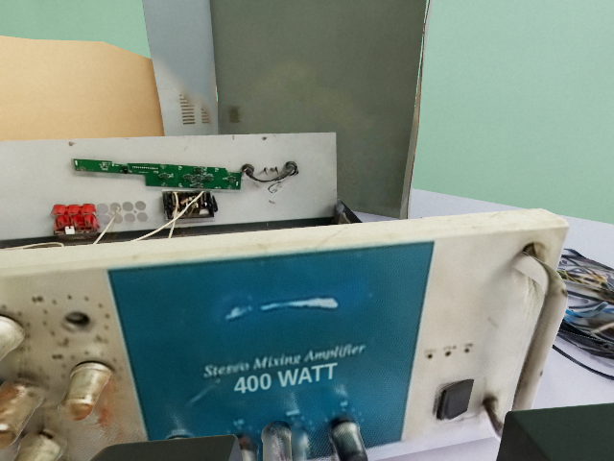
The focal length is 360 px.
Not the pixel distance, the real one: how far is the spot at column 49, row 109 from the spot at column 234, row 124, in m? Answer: About 0.294 m
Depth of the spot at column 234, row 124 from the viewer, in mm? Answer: About 696 mm
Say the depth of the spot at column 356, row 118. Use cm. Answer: About 56.9 cm
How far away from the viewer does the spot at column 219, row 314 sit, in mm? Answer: About 149 mm
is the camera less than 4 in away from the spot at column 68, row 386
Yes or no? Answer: No
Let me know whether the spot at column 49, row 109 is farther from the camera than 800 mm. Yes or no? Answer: No
